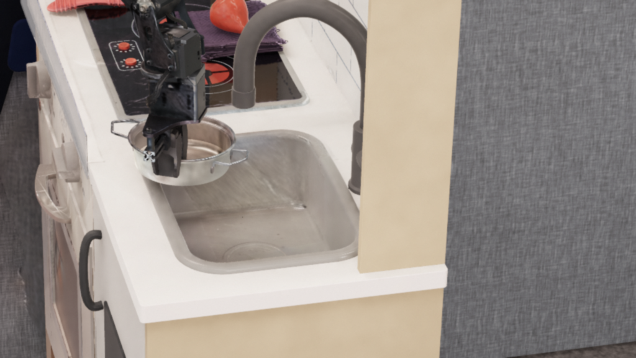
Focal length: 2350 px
the tap spout at [331, 15] or pixel [0, 120] in front	tap spout at [331, 15]
pixel [122, 253] camera distance (m)	2.12
which farther pixel [274, 328] or pixel [484, 64]	pixel [484, 64]
measured depth of pixel [204, 355] (m)	2.10
pixel [262, 315] depth (m)	2.10
pixel [125, 32] z distance from camera (m)	2.50
